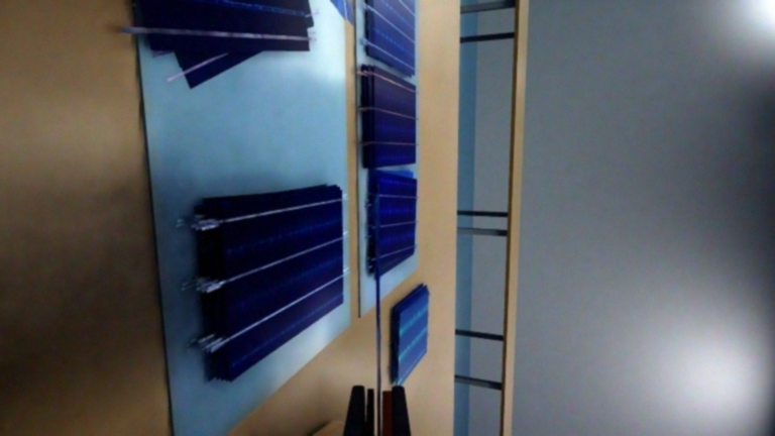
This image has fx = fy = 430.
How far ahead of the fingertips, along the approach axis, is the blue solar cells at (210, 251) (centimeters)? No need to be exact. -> 12cm.
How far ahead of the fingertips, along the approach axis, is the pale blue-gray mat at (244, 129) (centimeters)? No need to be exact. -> 18cm.
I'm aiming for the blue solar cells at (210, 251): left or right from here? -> Left.
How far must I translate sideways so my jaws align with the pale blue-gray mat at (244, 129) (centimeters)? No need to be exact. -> Left 9cm.
